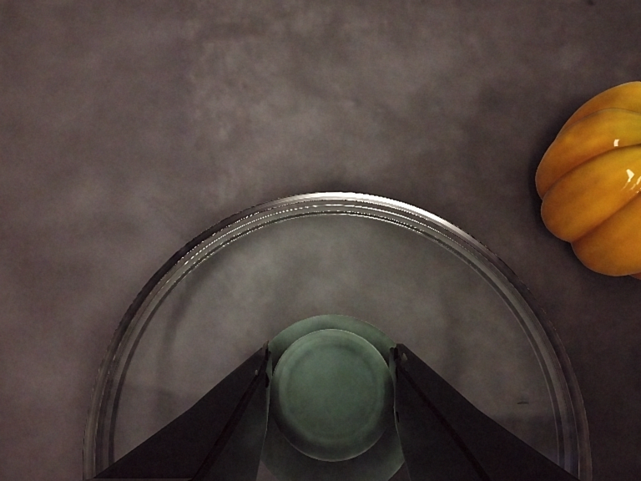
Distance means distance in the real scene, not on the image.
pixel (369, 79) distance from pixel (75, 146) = 159 mm.
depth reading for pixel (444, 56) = 247 mm.
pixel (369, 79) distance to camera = 241 mm.
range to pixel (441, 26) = 256 mm.
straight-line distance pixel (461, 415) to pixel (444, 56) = 216 mm.
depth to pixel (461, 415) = 86 mm.
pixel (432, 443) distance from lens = 86 mm.
